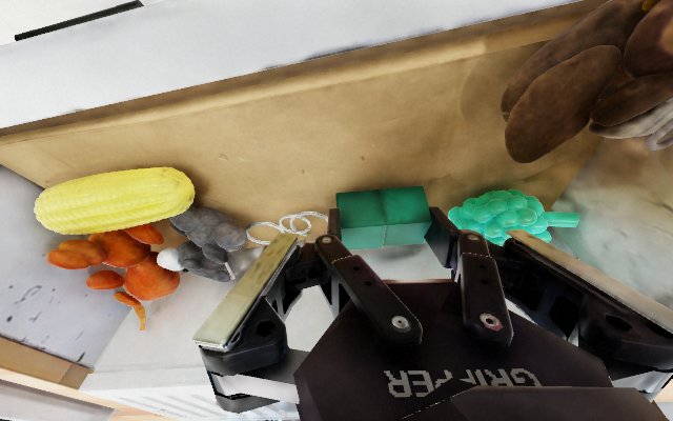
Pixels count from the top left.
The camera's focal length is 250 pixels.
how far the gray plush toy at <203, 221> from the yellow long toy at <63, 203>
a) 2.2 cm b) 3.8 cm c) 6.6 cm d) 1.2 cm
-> c
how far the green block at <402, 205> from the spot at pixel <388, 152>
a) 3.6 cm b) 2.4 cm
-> a
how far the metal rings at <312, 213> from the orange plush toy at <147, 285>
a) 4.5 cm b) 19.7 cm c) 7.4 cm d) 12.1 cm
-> d
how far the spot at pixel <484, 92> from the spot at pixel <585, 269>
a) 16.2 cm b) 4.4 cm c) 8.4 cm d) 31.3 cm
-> c
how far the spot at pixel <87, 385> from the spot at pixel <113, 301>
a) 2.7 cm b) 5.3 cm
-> b
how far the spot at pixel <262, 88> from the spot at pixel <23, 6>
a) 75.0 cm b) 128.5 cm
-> a
